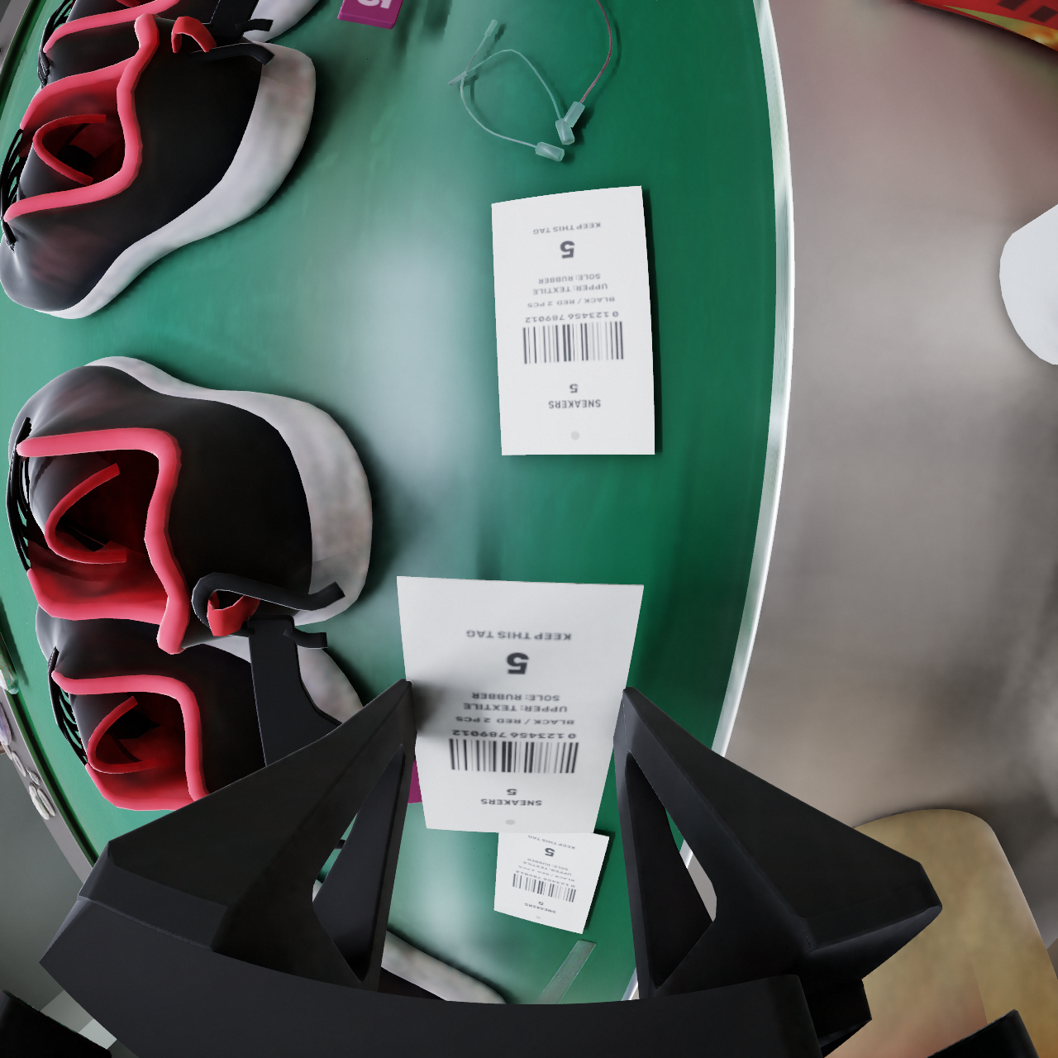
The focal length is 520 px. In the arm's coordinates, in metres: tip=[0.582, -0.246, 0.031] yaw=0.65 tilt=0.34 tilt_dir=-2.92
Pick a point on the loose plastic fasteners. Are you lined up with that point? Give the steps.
Loose plastic fasteners: pixel (556, 155)
Where the gripper would land: (576, 606)
Offset right in the image ≈ -0.012 m
Offset up in the image ≈ 0.141 m
Image right, in the arm's axes = (cos(yaw), sin(yaw)) = (cos(0.65), sin(0.65)) = (0.796, 0.605)
Image up, in the arm's axes = (-sin(yaw), cos(yaw)) = (-0.605, 0.796)
Move = offset right × image right + offset up × image up = -0.012 × (0.796, 0.605) + 0.141 × (-0.605, 0.796) = (-0.095, 0.105) m
Goal = tip + move = (0.582, -0.246) + (-0.095, 0.105) = (0.487, -0.141) m
Distance to move = √((-0.095)² + 0.105²) = 0.142 m
Lined up (within 0.02 m)? 0.142 ≥ 0.02, so no
